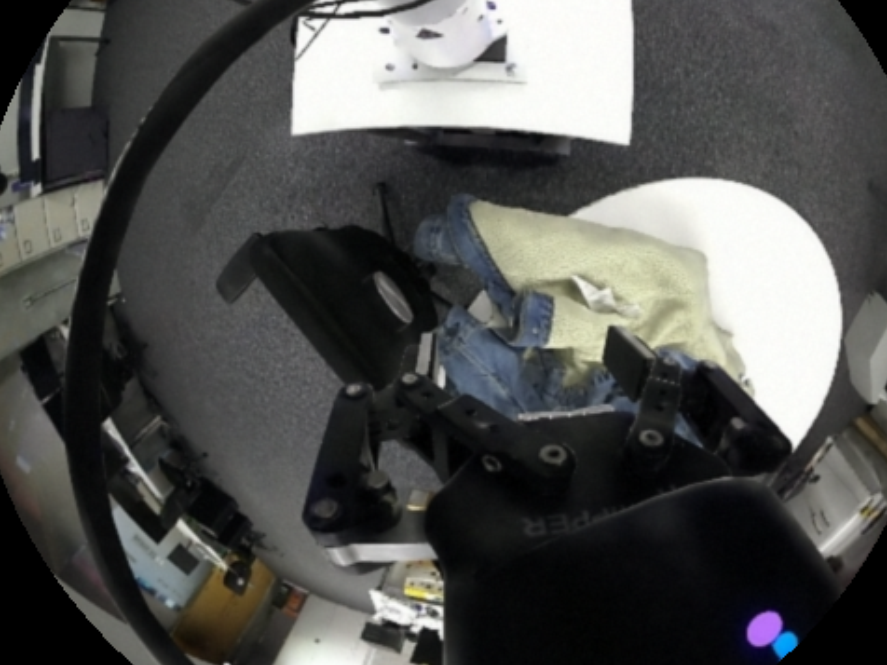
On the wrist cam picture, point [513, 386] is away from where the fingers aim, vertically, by 10.4 inches down.
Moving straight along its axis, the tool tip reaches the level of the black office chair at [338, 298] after 11.1 inches.
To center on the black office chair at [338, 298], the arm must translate left.
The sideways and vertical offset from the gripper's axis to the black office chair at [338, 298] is 7.7 inches left and 3.1 inches down.
